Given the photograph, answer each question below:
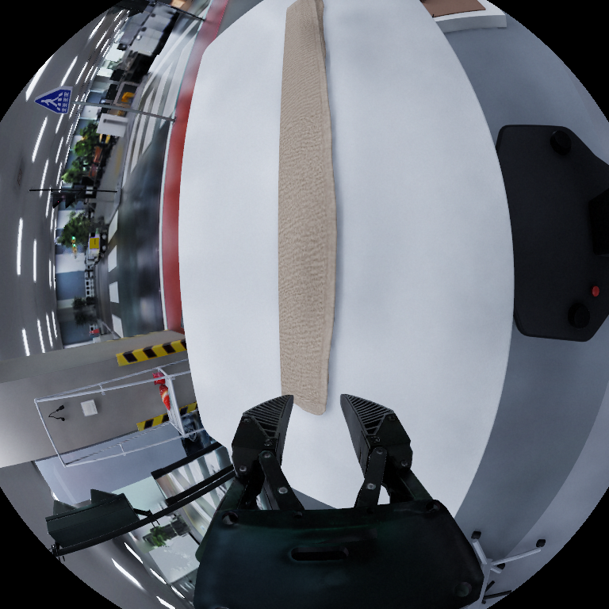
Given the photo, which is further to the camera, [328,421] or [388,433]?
[328,421]

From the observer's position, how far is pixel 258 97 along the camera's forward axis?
317 mm

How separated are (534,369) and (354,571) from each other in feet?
3.588

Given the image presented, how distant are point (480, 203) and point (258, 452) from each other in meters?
0.261

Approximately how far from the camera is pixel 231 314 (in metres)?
0.406

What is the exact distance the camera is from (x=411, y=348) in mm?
233

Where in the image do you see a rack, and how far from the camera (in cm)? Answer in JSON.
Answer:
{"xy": [177, 419], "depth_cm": 165.6}

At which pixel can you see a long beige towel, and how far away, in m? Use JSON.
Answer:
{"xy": [308, 216], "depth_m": 0.275}

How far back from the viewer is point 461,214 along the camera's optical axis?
186 millimetres

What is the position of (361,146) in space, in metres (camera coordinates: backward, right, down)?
(-0.235, 0.065, -0.181)

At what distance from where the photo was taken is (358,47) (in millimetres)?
201

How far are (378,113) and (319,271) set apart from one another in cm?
20.5

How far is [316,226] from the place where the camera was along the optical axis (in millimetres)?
273

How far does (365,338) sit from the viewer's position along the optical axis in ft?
0.867

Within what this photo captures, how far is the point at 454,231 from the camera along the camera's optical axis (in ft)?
0.634

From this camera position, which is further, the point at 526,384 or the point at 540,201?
the point at 526,384

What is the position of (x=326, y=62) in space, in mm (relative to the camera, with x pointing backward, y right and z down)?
(-234, 32, -358)

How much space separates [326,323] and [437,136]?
0.244 m

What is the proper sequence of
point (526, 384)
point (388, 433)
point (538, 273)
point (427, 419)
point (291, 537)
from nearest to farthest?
point (291, 537) < point (388, 433) < point (427, 419) < point (538, 273) < point (526, 384)
